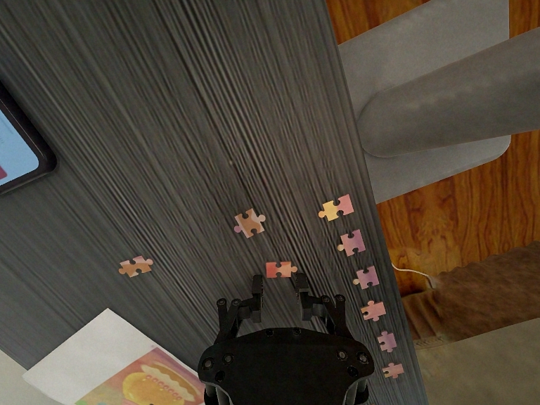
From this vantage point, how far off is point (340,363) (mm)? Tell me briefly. The distance between the lens and point (340,363) is 101 millimetres.
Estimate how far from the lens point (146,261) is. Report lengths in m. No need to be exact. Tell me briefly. From the lens, point (146,261) is about 0.17 metres away.
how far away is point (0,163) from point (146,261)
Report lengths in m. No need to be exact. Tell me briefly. Point (146,261) and point (0,163) sit about 0.11 metres from each other.
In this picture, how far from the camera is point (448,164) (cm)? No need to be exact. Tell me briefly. The range from the camera to point (448,164) is 60 centimetres.
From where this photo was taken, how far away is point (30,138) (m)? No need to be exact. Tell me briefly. The distance between the lens and point (30,138) is 0.13 metres.
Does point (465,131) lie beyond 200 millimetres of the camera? Yes.
